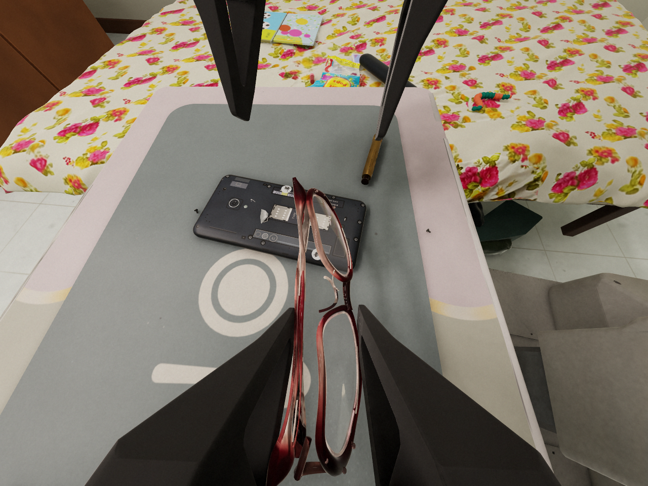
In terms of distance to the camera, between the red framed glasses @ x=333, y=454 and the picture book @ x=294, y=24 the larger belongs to the picture book.
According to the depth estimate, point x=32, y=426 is 13.8 cm from the camera.
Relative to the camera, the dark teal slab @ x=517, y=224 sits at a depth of 77.7 cm.
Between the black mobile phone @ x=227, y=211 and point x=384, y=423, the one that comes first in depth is point x=384, y=423.
